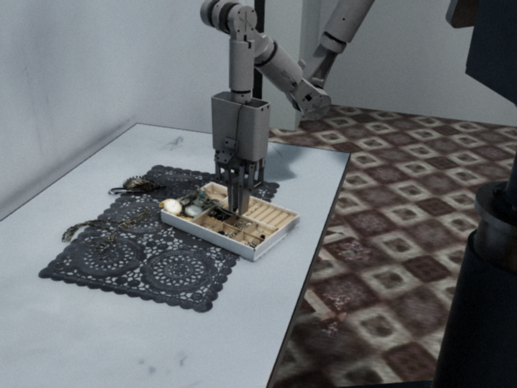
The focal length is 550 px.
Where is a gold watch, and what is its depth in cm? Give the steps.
Pixel: (171, 203)
Edge pixels: (162, 201), (181, 210)
Span in the image = √((181 − 162)² + (210 − 201)²) = 21 px
True span ≈ 4.1 cm
Depth = focal length × true span ÷ span in the image = 550 × 4.1 ÷ 21 = 107.4 cm
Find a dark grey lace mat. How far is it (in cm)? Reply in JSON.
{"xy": [139, 255], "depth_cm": 95.3}
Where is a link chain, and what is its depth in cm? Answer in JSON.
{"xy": [73, 230], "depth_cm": 101.4}
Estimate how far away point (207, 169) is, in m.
1.27
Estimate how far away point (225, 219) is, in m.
1.04
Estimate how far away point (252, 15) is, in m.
0.84
